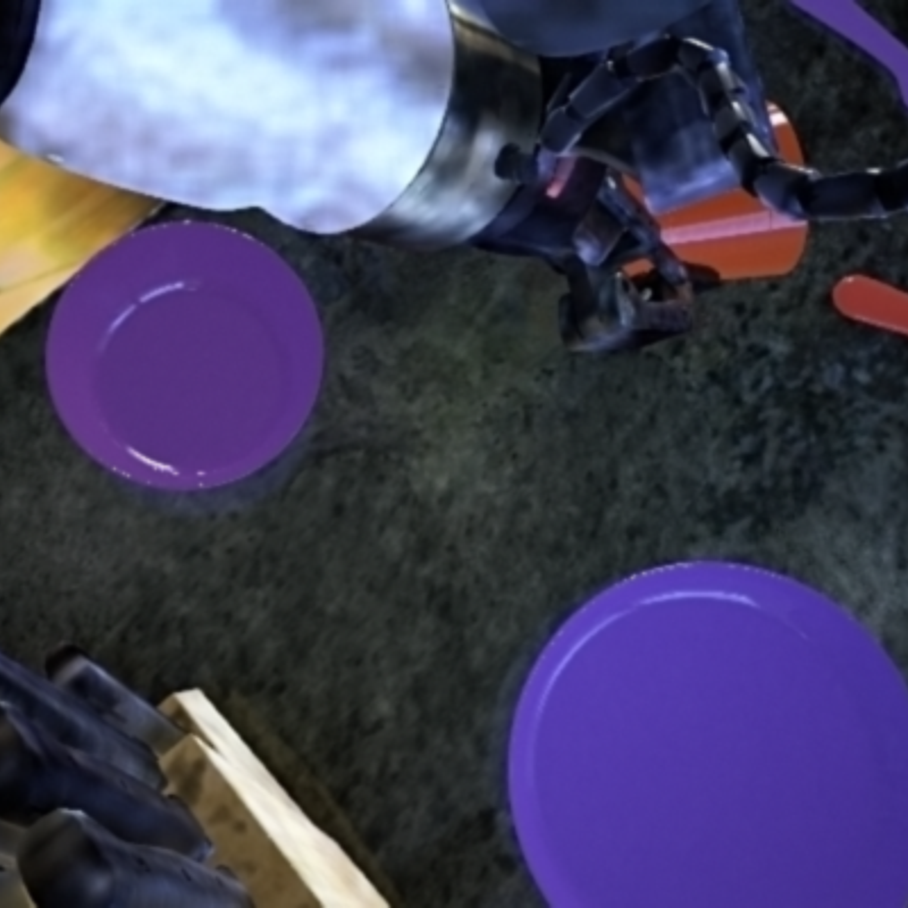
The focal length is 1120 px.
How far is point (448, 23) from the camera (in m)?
0.32
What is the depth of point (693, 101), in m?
0.32
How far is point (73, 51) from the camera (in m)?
0.25
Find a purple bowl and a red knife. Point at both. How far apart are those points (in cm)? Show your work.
Purple bowl: at (173, 343), depth ≈ 53.0 cm
Red knife: at (877, 305), depth ≈ 53.7 cm
Gap across the image ≈ 33.7 cm
Depth gap = 53.7 − 53.0 = 0.7 cm
Total distance = √(gap across the image² + depth gap²) = √(33.7² + 0.7²) = 33.7 cm
